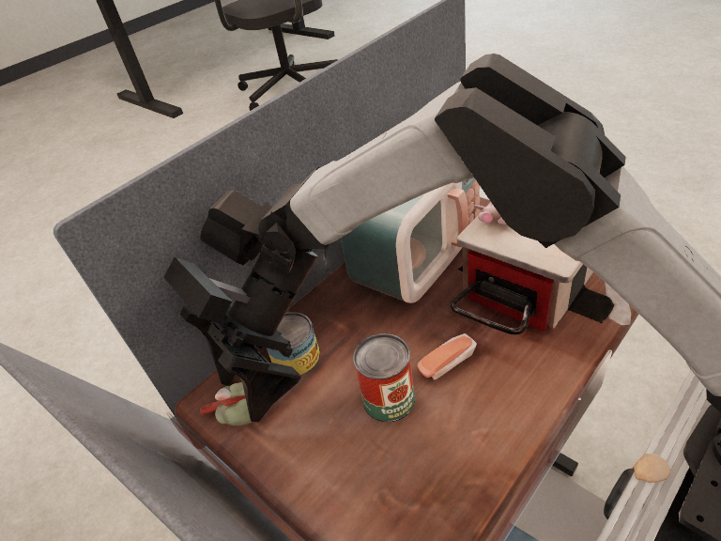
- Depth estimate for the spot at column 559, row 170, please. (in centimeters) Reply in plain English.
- About 33.8 cm from the camera.
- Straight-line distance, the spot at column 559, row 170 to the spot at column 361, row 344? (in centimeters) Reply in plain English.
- 32.5 cm or so.
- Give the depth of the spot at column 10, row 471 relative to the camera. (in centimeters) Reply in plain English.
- Its depth is about 141.3 cm.
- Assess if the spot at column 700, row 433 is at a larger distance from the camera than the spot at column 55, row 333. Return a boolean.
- False
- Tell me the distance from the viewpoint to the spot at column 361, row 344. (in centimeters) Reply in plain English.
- Close to 59.9 cm.
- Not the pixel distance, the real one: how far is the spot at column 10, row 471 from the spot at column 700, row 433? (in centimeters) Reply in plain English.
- Close to 160.0 cm.
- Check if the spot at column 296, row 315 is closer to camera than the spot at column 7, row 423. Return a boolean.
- True
